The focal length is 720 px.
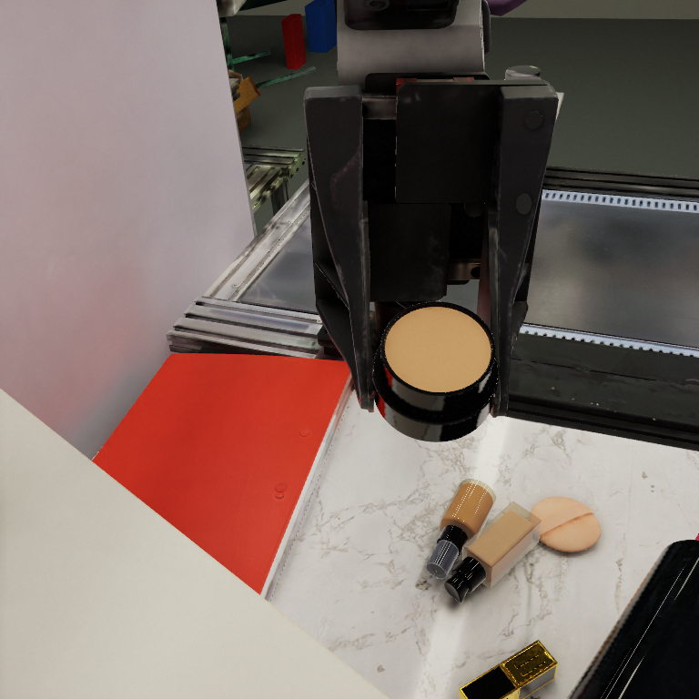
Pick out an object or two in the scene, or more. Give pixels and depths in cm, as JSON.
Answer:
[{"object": "beige foundation bottle", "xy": [494, 538], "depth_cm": 62.0}, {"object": "peach round powder puff", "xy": [566, 519], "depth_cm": 65.6}, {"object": "small jar", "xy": [449, 361], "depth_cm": 25.1}]

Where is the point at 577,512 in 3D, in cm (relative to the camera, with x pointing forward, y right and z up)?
(66.1, 20.8, -14.9)

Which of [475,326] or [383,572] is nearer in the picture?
[475,326]

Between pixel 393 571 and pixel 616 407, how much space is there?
1.030ft

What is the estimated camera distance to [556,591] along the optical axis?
61.2 cm

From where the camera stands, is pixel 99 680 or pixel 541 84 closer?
pixel 99 680

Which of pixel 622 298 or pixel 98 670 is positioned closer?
pixel 98 670

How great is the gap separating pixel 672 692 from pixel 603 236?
2.625 feet

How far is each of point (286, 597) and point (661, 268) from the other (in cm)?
67.3

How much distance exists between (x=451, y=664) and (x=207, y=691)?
0.409m

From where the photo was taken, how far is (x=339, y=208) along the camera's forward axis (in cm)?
28.2

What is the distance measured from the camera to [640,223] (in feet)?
3.518

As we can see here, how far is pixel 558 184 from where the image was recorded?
3.928 feet

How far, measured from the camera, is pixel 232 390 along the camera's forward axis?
32.61 inches

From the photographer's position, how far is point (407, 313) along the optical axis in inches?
10.39

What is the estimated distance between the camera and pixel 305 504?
0.697 m

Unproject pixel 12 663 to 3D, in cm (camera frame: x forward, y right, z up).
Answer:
(21.9, -10.2, -9.5)

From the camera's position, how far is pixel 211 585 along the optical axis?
0.235m
